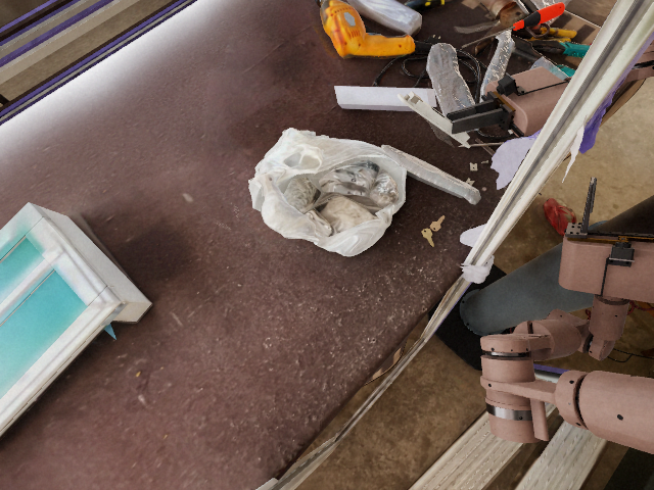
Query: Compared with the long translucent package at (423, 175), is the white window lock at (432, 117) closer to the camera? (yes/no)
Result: Yes
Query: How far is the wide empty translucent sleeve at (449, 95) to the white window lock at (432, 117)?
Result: 29.7 cm
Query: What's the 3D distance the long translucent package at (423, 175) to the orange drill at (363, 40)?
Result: 42.4 cm
